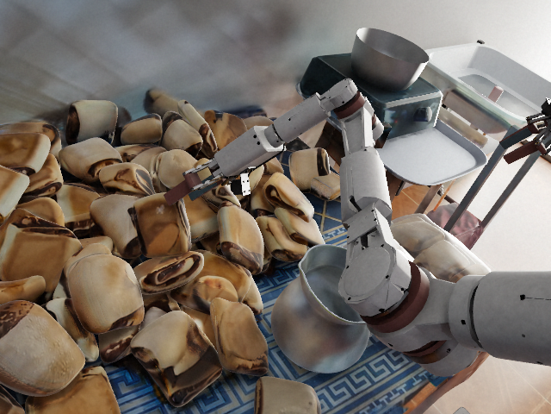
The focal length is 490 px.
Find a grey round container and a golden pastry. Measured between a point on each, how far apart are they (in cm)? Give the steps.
Grey round container: pixel (400, 57), depth ≈ 141.7 cm
Golden pastry: pixel (238, 320), depth ≈ 77.9 cm
Difference across the image ≈ 74.4 cm
Depth difference = 141.7 - 77.9 = 63.8 cm
Straight-line distance = √(difference across the image² + depth difference²) = √(74.4² + 63.8²) = 98.0 cm
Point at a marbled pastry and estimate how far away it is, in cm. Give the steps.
Position in the image: (182, 350)
Edge pixels: (152, 322), (203, 389)
Apparent size = √((203 - 152)² + (389 - 322)²) = 84 px
Real size ≈ 12.5 cm
Depth = focal length · real size / apparent size = 490 · 12.5 / 84 = 72.9 cm
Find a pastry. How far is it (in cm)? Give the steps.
Position in the image: (157, 219)
Edge pixels: (156, 194), (168, 255)
Apparent size = √((168 - 156)² + (255 - 194)²) = 62 px
Real size ≈ 10.7 cm
Depth = focal length · real size / apparent size = 490 · 10.7 / 62 = 84.6 cm
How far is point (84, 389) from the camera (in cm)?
66.5
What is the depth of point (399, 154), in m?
1.289
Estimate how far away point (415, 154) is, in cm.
131.3
